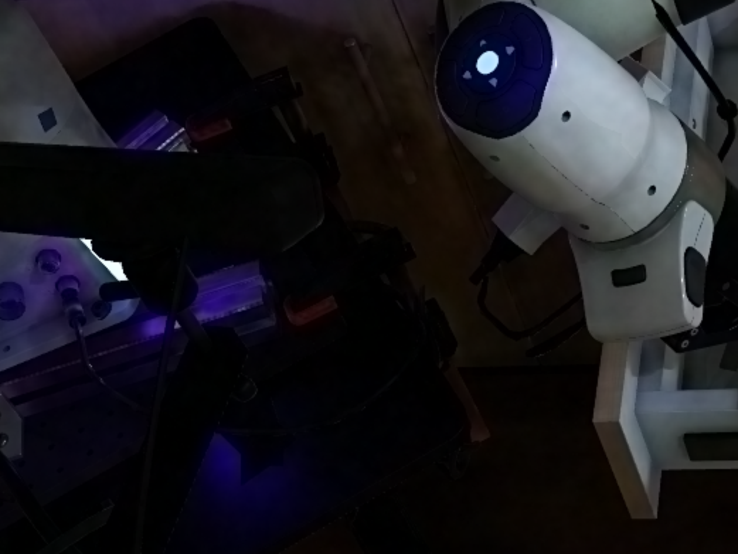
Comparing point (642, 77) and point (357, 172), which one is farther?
point (357, 172)

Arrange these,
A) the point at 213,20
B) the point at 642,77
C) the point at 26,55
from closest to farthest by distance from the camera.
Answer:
the point at 642,77, the point at 26,55, the point at 213,20

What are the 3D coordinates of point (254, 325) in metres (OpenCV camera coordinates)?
(-0.087, 0.036, 1.214)

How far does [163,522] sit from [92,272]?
547 mm

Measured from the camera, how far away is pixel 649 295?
0.88 meters

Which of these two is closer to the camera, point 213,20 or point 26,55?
point 26,55

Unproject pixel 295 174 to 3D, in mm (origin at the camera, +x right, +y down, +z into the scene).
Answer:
(-28, -38, 603)

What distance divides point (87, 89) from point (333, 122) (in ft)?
0.92

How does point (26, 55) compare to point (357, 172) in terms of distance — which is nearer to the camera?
point (26, 55)

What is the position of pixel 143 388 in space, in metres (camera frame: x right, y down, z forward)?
(-0.172, 0.085, 1.228)

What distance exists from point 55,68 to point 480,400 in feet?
3.46

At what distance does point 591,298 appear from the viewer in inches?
35.37

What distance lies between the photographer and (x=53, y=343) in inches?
47.15

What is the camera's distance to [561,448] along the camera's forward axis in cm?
198.4

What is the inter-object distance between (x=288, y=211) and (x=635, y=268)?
1.101 feet

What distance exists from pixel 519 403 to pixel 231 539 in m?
0.97

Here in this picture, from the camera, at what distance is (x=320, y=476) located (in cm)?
113.6

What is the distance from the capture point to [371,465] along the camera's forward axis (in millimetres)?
1128

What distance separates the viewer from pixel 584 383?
6.682 feet

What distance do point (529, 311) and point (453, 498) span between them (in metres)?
0.28

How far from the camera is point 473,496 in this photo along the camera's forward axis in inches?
77.97

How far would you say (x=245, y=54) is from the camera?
162.5 centimetres

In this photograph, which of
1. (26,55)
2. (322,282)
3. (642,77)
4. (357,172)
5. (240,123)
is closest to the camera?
(642,77)
